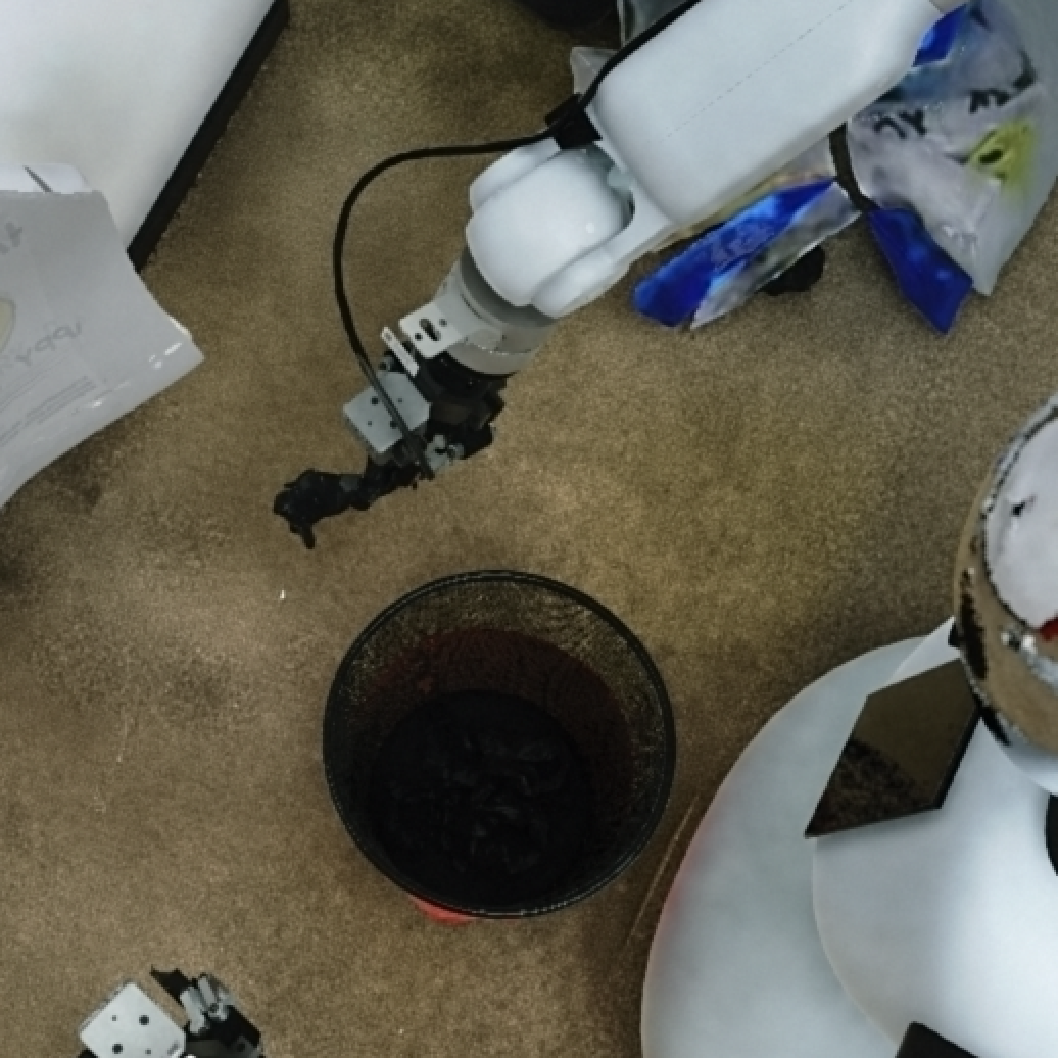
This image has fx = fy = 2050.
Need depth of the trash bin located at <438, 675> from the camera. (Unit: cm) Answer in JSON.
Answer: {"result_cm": 159}
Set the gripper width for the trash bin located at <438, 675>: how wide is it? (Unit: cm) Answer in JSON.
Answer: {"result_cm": 24}
